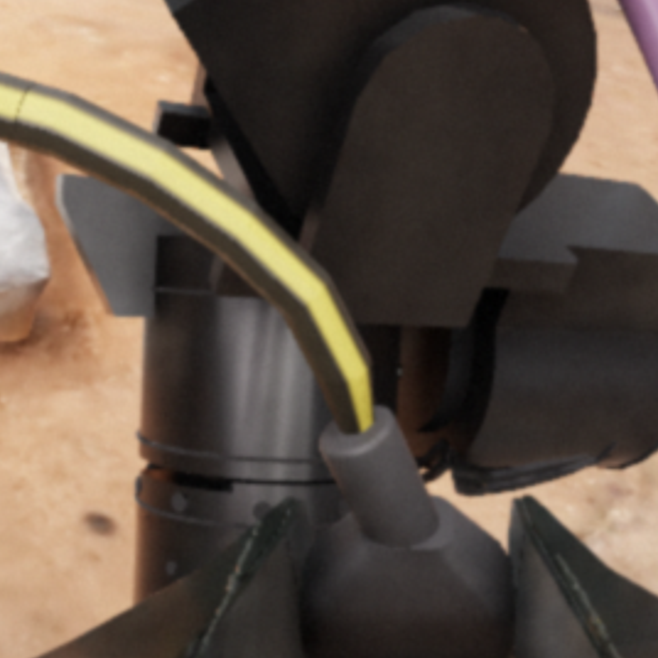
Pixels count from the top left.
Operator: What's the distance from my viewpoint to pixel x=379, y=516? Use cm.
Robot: I'd say 12.2 centimetres.
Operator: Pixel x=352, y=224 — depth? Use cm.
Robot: Estimated at 16.3 centimetres.
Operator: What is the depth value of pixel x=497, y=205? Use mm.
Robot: That's 170 millimetres.
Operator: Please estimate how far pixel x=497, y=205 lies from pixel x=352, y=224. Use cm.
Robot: It comes to 2.6 centimetres.
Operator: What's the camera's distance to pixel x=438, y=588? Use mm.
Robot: 126 millimetres.
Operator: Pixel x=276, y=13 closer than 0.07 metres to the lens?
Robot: Nope
